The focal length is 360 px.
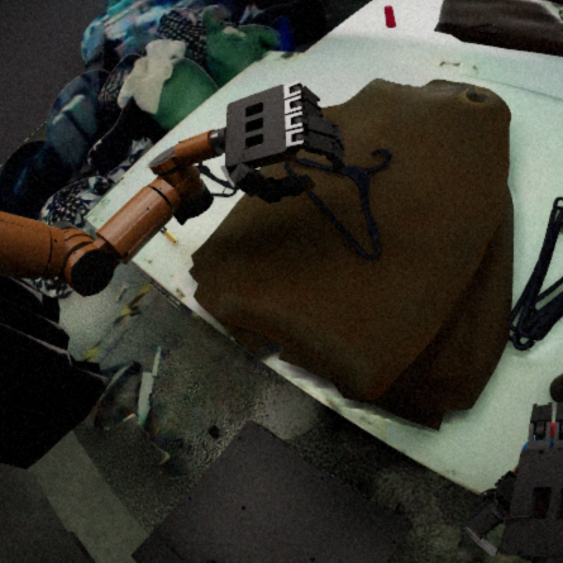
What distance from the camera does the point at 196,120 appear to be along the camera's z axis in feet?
4.081

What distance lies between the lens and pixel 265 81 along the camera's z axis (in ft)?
4.145

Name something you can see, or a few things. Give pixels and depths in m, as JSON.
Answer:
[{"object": "brown garment", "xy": [406, 296], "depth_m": 0.584}]

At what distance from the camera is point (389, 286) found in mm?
606

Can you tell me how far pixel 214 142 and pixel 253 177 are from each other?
108 mm

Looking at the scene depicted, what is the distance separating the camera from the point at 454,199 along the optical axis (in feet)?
2.077

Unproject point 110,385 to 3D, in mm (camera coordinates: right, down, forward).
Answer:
(-777, 503, 1503)

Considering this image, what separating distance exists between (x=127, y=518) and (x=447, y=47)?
2.335m

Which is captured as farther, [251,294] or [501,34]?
[501,34]

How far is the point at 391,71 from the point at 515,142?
54.1 cm

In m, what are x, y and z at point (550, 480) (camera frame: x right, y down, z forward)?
(0.270, 0.214, 0.259)

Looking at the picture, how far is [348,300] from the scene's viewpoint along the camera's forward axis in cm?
62.0

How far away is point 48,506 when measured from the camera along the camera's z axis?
30.3 cm

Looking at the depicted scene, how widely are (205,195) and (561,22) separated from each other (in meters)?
1.704

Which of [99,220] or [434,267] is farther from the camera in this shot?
[99,220]

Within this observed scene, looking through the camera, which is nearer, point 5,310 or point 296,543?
point 296,543

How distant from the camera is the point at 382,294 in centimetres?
60.6

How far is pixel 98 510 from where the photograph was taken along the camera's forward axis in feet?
4.220
